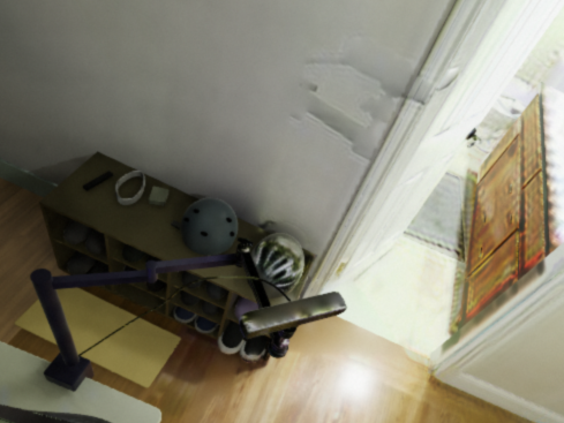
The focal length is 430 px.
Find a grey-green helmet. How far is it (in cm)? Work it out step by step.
Position in the image: (212, 219)
Edges: (187, 247), (231, 207)
Size in pixels = sqrt((231 - 187)^2 + (247 - 207)^2) = 59 px
Real size ≈ 22.7 cm
Depth = focal length * real size / size in pixels = 430 * 22.7 / 59 = 165.4 cm
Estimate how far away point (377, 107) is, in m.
1.288
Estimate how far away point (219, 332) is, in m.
1.888
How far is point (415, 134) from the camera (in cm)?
145.1
